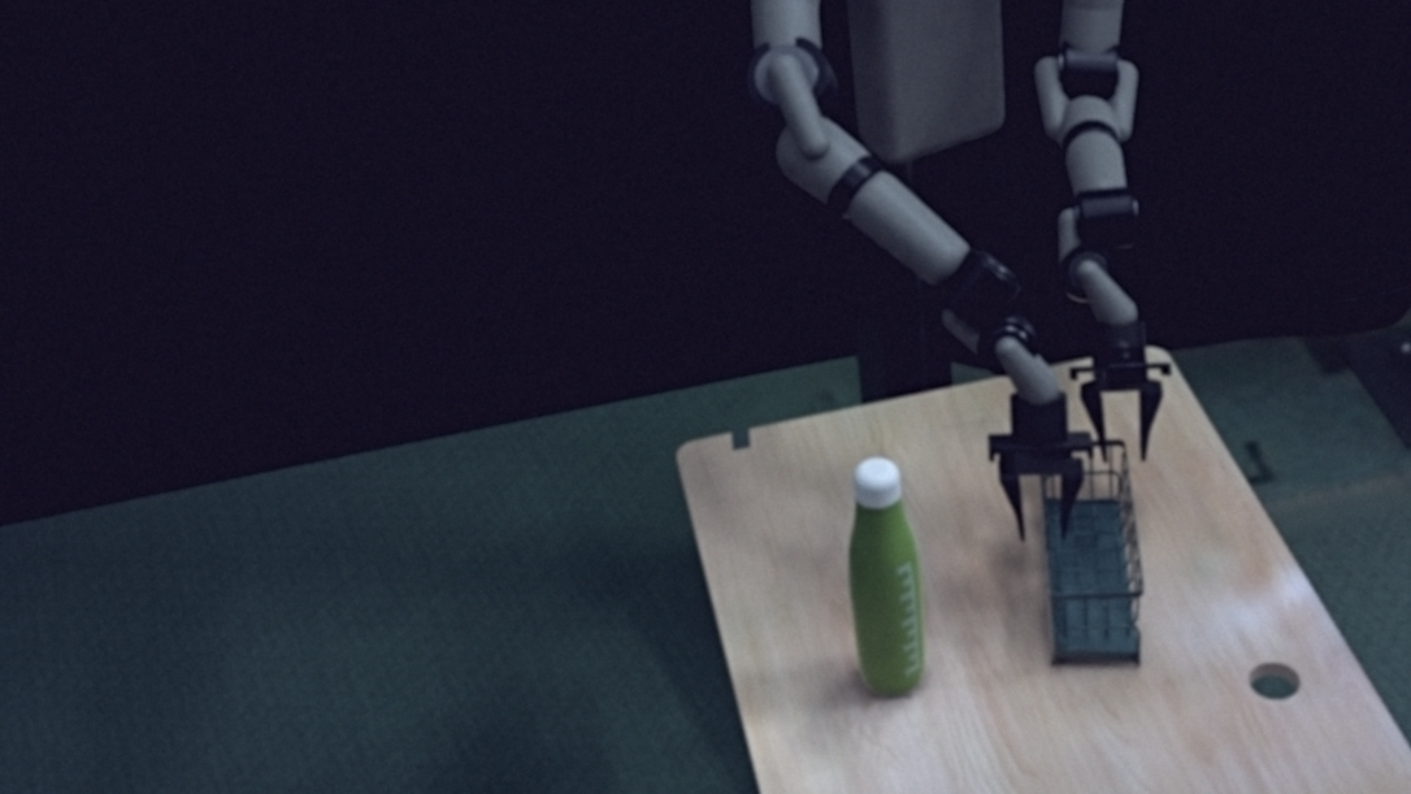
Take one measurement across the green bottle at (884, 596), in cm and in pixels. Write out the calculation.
Physical span ≈ 7.0 cm
Edges: (849, 600), (922, 593)
Span in pixels = √((922 - 849)² + (600 - 593)²) = 73 px
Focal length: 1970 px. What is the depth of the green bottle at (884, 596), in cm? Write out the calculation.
Depth = focal length · physical span / span in pixels = 1970 · 7.0 / 73 = 188.9 cm
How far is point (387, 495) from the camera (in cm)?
333.8
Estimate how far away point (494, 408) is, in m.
3.445
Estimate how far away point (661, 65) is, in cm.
314.0
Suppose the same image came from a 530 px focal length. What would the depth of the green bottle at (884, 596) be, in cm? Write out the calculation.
Depth = focal length · physical span / span in pixels = 530 · 7.0 / 73 = 50.8 cm
